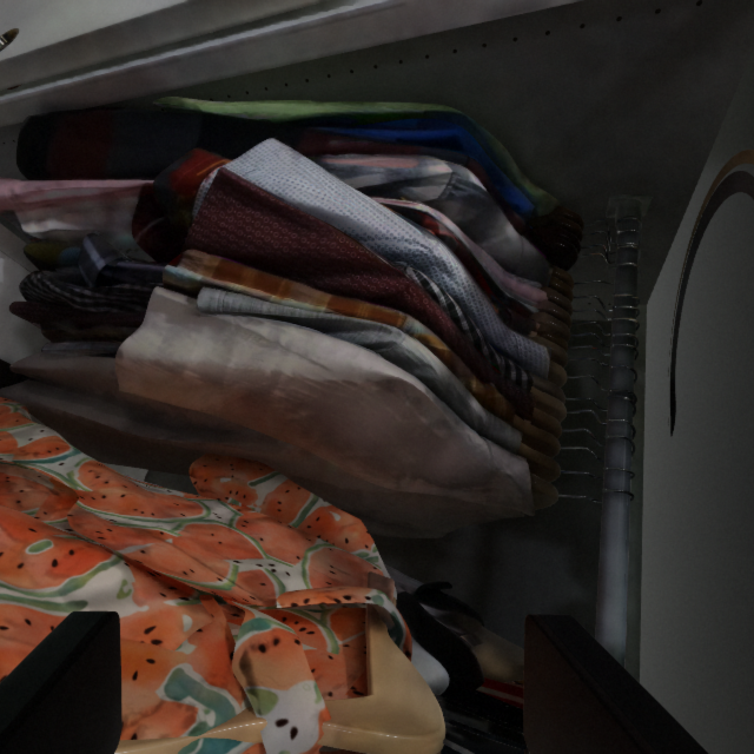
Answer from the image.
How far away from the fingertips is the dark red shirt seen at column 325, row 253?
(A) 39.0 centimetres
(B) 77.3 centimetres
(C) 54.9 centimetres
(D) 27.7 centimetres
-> A
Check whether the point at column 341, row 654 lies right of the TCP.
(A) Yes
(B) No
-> A
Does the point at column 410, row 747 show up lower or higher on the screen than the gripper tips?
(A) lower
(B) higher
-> A
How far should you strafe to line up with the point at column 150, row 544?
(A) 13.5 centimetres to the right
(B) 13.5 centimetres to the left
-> B
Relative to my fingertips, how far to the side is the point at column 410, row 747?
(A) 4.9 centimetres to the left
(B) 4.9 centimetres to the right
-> B
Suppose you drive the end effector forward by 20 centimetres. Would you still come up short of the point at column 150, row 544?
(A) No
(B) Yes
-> B
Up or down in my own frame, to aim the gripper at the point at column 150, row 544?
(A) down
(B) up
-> A
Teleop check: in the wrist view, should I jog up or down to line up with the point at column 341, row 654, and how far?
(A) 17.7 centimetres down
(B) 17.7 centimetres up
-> A
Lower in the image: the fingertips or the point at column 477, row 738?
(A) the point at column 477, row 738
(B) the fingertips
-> A
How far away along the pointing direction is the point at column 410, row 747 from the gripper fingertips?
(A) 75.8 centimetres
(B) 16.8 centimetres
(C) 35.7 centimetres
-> B
